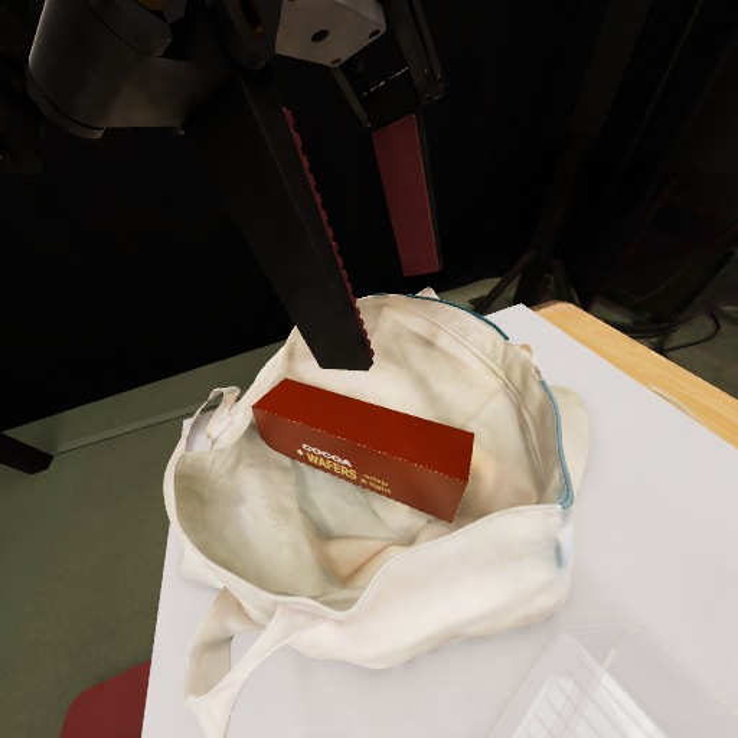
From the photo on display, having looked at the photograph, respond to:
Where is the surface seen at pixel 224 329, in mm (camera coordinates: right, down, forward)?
(-704, -193, 1299)

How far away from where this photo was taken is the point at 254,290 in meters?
1.225

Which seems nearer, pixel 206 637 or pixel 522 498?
pixel 206 637

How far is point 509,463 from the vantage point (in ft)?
0.719

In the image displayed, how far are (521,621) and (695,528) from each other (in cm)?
16.9

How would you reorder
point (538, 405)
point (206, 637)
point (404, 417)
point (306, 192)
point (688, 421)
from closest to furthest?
1. point (306, 192)
2. point (206, 637)
3. point (538, 405)
4. point (404, 417)
5. point (688, 421)

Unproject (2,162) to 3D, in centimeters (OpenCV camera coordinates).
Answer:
(-28.3, -16.0, 20.6)

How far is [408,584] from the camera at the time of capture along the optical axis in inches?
4.82

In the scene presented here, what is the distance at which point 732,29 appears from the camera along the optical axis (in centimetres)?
74.4

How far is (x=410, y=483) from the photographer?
19.6 cm

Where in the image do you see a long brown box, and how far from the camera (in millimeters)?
(440, 479), 180 millimeters

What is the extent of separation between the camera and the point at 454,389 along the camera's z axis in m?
0.251

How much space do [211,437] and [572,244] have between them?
1.838m

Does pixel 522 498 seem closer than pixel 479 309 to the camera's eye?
Yes

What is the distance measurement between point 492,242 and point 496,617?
5.589 ft

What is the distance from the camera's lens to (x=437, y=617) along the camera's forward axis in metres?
0.135

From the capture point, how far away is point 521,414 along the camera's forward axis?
0.203 meters

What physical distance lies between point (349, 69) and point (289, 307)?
0.112m
